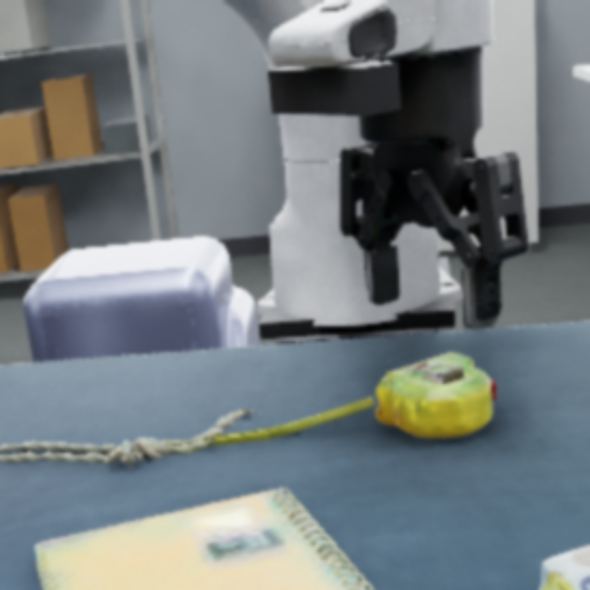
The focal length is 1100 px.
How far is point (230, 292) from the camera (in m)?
1.279
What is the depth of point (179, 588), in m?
0.547
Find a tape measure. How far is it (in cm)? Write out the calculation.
Position in the image: (434, 395)
Edges: (375, 394), (497, 394)
Size in the image = 497 - 375 = 122 px
Physical size: about 8.1 cm
Distance from the camera = focal length * physical size / size in the image = 1100 * 8.1 / 122 = 73.0 cm
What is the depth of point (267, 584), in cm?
54.0
